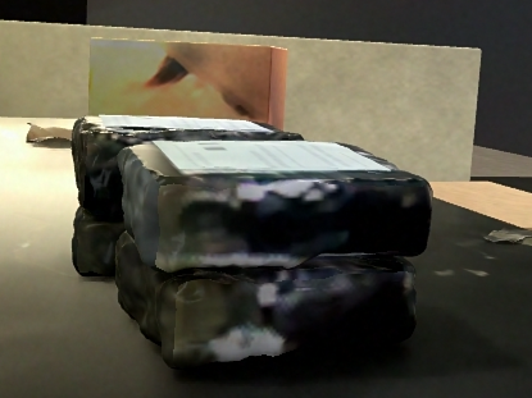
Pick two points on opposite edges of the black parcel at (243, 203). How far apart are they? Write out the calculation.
Physical span ≈ 19.3 cm
Edge pixels: (121, 208), (433, 197)
Span in the image = √((433 − 121)² + (208 − 197)²) = 312 px
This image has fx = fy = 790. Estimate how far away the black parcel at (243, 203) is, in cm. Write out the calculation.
Distance from the camera = focal length × physical span / span in the image = 790 × 19.3 / 312 = 48.9 cm
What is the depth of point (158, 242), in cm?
45.8
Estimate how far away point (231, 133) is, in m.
0.64
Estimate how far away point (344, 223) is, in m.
0.48
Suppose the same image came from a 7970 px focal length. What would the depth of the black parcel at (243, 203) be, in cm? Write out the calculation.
Distance from the camera = focal length × physical span / span in the image = 7970 × 19.3 / 312 = 493.0 cm
